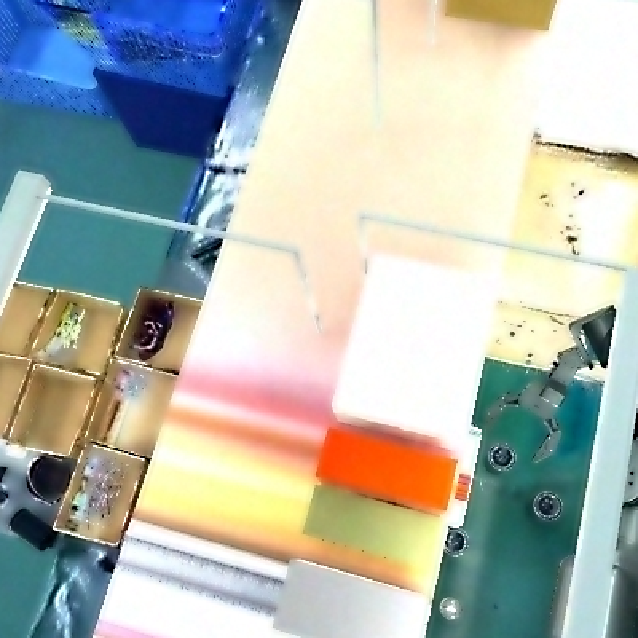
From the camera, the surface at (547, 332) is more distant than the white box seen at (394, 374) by 0.67 metres.
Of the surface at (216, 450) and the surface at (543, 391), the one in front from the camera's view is the surface at (216, 450).
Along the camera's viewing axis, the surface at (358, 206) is 1.40 metres out.
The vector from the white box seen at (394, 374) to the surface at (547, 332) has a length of 0.81 metres.
